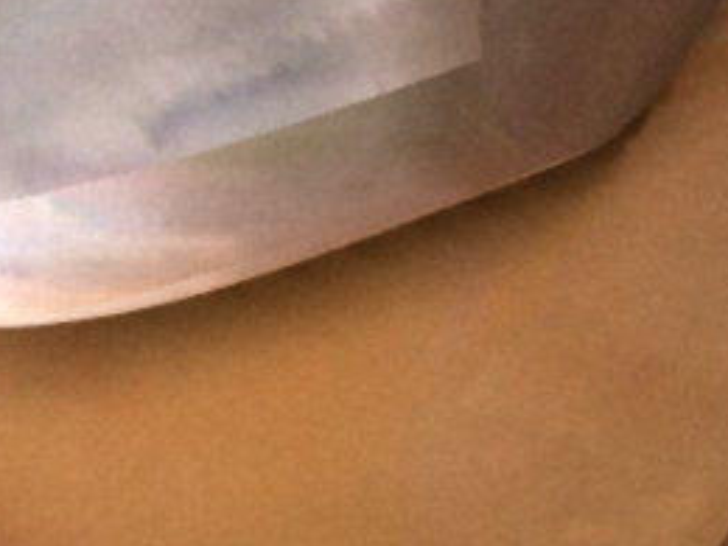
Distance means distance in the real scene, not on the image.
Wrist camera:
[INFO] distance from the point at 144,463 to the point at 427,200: 37 millimeters
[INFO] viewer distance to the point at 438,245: 127 millimeters
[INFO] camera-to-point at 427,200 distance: 117 millimeters
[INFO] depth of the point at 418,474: 108 millimeters
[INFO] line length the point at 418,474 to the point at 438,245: 28 millimeters
